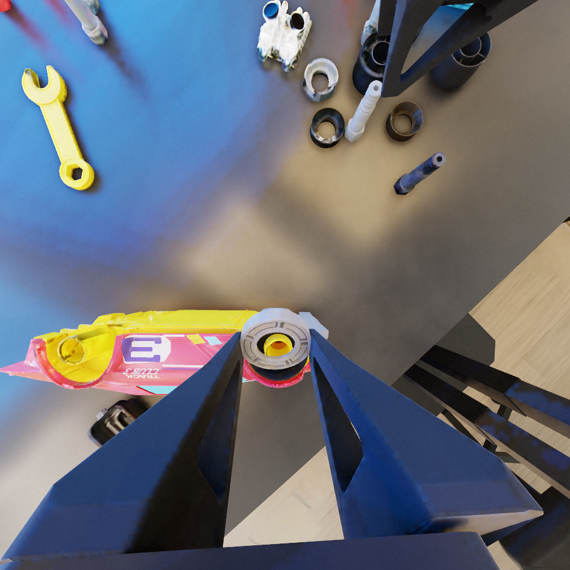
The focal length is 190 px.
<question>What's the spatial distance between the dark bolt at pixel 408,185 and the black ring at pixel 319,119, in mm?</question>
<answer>129 mm.</answer>
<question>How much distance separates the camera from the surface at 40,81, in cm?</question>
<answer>21.7 cm.</answer>
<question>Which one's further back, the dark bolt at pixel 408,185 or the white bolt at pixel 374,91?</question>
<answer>The dark bolt.</answer>
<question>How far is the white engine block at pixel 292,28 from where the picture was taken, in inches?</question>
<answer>8.4 in.</answer>
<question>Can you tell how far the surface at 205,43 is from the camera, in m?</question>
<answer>0.228 m.</answer>
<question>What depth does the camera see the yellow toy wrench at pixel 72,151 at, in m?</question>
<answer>0.215 m.</answer>
